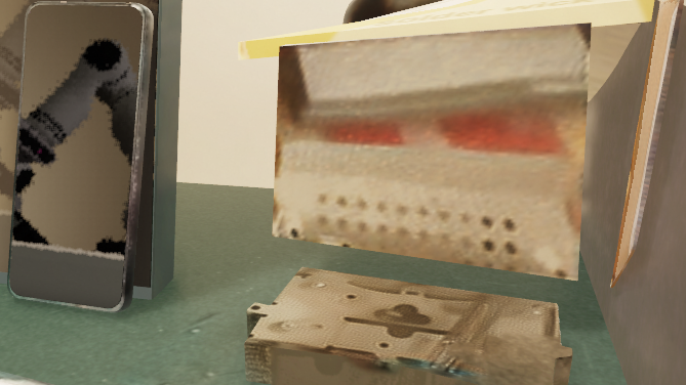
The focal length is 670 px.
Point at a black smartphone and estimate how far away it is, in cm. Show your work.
Location: (68, 109)
Edge pixels: (68, 307), (90, 2)
Size in the image = sqrt((90 - 68)^2 + (307 - 2)^2) = 306 px
Physical size ≈ 15.9 cm
Depth = focal length * physical size / size in the image = 670 * 15.9 / 306 = 34.8 cm
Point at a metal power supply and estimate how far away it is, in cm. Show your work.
Location: (397, 348)
Edge pixels: (247, 309), (568, 377)
Size in the image = sqrt((568 - 247)^2 + (377 - 309)^2) = 328 px
Physical size ≈ 14.3 cm
Depth = focal length * physical size / size in the image = 670 * 14.3 / 328 = 29.2 cm
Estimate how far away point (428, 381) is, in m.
0.27
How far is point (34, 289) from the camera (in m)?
0.36
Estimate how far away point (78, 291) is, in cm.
35.1
